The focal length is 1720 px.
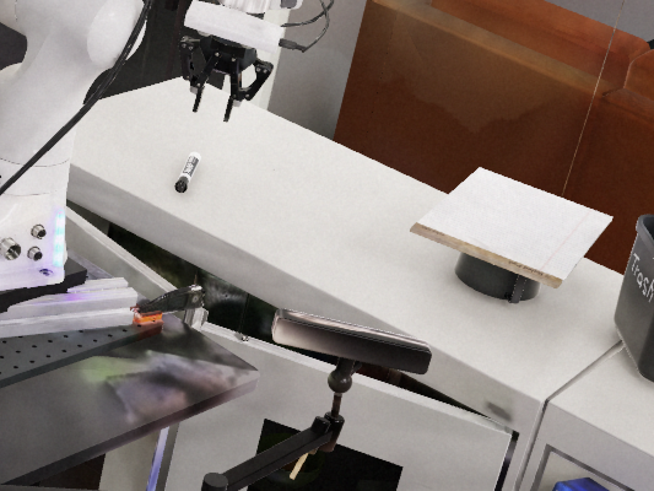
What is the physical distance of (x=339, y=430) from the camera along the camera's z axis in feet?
6.239

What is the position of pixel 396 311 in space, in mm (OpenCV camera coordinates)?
(94, 88, 2310)

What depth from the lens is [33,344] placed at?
2.068m

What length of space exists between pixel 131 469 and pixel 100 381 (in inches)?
17.74

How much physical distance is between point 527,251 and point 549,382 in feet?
0.695

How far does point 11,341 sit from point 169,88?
0.876 m

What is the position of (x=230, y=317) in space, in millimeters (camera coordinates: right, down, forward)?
(-147, 109, 2601)

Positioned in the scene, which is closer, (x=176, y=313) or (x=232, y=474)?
(x=232, y=474)

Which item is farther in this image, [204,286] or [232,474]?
[204,286]

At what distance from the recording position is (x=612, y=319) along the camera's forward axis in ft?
7.998

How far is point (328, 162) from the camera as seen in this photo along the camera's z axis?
2.718 m

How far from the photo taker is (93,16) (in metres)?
1.899

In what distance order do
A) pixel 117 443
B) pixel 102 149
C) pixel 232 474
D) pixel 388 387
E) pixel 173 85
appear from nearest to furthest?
pixel 232 474 < pixel 117 443 < pixel 388 387 < pixel 102 149 < pixel 173 85

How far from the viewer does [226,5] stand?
7.870 ft

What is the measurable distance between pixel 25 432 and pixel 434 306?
659 mm

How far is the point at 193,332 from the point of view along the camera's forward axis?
87.00 inches

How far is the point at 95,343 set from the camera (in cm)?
210.3

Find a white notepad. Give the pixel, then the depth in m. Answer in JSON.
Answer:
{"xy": [476, 227], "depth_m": 2.386}
